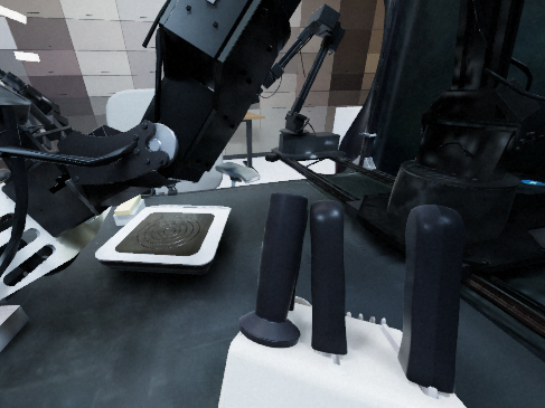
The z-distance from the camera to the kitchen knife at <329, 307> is 80 mm.
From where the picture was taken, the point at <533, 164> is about 426 mm away.
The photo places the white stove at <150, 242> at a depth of 289 mm.
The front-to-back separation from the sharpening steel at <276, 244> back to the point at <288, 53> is 596 mm.
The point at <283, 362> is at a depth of 71 mm.
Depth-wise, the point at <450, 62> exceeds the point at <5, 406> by 331 mm.
